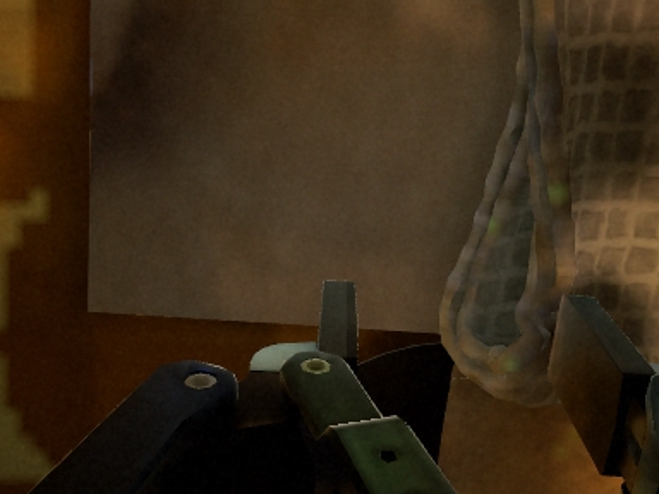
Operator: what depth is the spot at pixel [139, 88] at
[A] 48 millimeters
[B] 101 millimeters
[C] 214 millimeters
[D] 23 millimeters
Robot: C
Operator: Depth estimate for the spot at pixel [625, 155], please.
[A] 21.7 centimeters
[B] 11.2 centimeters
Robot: A
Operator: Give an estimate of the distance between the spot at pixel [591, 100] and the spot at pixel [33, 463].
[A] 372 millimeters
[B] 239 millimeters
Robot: B
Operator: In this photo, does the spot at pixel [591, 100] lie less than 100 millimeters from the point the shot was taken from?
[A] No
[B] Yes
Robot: A
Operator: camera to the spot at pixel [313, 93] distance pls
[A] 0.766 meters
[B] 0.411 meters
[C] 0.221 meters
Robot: C
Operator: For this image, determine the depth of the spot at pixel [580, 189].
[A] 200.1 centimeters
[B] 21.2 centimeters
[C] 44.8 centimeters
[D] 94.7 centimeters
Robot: B
